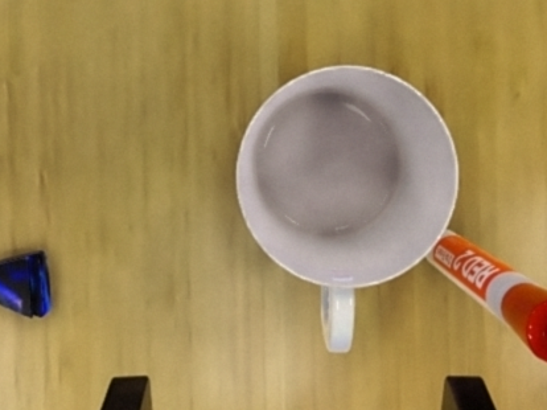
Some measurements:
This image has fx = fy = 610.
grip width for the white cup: 75 mm
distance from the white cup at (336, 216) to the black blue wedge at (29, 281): 139 mm
